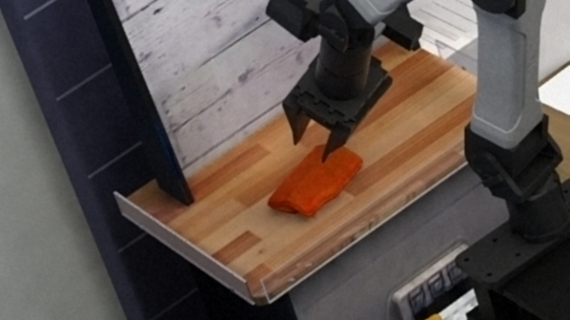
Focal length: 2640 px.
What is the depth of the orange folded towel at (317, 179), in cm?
320.4
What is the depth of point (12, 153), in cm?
329.9
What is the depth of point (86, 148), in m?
3.177
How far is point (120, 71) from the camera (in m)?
3.040
